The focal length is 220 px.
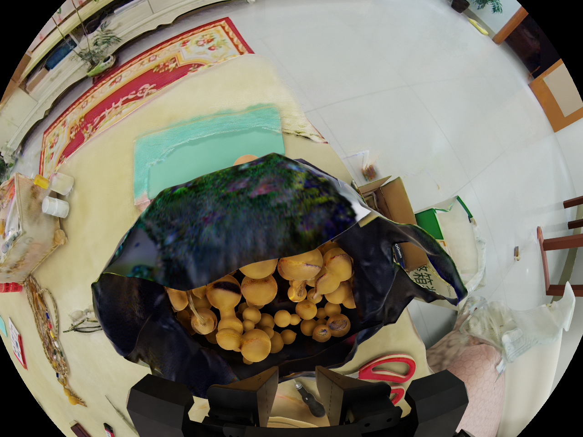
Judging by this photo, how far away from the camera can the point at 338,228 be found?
0.416 feet

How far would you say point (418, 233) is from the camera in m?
0.136

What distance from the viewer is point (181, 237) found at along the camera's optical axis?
0.131m

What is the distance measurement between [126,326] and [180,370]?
73 millimetres

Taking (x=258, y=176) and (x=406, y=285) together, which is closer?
(x=258, y=176)

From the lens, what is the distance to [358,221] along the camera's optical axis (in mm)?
126

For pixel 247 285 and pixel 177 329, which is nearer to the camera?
pixel 177 329

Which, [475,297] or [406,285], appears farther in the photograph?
[475,297]

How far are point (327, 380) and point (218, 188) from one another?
0.158m

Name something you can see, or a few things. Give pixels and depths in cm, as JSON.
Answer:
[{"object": "red handled scissors", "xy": [399, 357], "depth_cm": 24.0}, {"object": "gourd", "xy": [256, 348], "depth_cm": 18.0}]

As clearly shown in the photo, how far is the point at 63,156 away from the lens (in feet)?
2.295

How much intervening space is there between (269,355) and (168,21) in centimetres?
174.7

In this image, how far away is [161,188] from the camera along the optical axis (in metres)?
0.258

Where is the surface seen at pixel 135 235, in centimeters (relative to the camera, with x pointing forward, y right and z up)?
(13.7, -12.1, -1.3)

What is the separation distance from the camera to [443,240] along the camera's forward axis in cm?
42.5

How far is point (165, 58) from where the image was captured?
826mm

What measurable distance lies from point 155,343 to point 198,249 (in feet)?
0.430

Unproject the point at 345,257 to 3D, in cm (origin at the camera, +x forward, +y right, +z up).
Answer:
(20.8, 5.4, -3.9)
